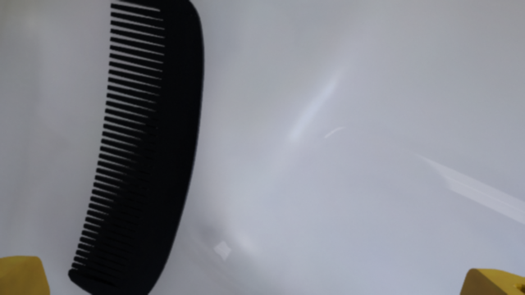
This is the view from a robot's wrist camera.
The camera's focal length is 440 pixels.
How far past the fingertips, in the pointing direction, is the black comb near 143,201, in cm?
5.9 cm
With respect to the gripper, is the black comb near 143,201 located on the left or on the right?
left
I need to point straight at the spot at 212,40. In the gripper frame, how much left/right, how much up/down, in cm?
left by 1.7 cm, up by 2.5 cm
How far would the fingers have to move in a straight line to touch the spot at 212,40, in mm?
97 mm
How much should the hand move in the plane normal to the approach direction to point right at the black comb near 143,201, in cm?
left by 4.1 cm, down by 2.4 cm
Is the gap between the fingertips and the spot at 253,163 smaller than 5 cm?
no
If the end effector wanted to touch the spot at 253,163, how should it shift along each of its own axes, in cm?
left by 0.2 cm, down by 3.3 cm, forward by 10.0 cm
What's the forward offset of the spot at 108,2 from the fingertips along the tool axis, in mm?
95 mm
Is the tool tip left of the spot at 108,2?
no
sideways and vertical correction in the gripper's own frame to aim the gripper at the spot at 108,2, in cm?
left by 5.4 cm, up by 3.8 cm
